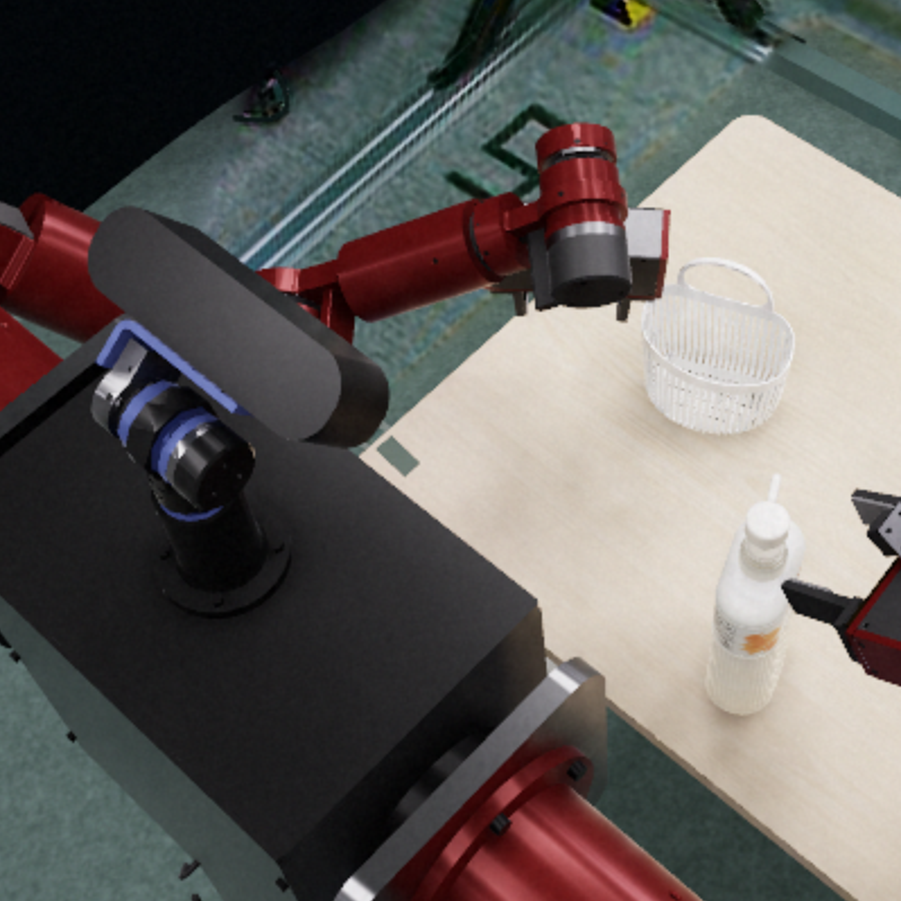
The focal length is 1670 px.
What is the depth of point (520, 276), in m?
1.359
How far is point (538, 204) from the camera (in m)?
1.172
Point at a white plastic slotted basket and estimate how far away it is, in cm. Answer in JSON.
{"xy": [739, 391], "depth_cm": 144.8}
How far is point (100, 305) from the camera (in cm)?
115.3
